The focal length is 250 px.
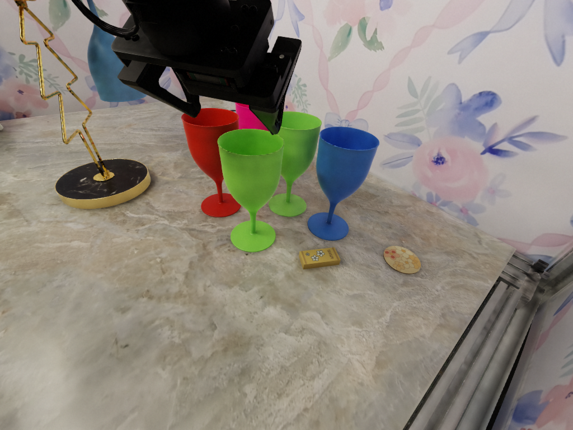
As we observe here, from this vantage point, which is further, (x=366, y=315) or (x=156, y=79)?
(x=366, y=315)

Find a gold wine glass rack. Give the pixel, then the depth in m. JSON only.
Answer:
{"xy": [132, 179], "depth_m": 0.481}

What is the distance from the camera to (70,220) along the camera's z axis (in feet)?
1.346

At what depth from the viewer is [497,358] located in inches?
12.86

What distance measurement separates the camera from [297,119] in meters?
0.419

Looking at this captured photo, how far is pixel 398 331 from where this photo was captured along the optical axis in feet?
0.991

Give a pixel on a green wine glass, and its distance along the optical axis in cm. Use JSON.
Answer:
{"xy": [258, 166], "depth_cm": 28.7}

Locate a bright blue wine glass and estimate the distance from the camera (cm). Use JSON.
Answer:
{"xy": [336, 144], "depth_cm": 38.6}

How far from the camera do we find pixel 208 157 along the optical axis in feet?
1.200

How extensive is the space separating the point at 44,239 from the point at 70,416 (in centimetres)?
27.6

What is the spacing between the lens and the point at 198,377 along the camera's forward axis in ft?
0.820

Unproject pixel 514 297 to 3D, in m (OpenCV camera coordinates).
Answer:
(0.342, 0.123, 0.368)

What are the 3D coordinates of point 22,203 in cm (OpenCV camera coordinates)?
(-46.9, -2.0, 43.5)

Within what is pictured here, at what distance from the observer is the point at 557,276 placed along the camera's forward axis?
0.410 metres

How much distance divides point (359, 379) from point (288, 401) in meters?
0.078

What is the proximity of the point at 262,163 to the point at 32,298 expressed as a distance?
0.329 meters

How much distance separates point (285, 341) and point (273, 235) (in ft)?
0.560

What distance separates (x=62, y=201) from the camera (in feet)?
1.465

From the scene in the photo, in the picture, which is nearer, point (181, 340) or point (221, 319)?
point (181, 340)

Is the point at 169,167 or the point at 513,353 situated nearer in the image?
the point at 513,353
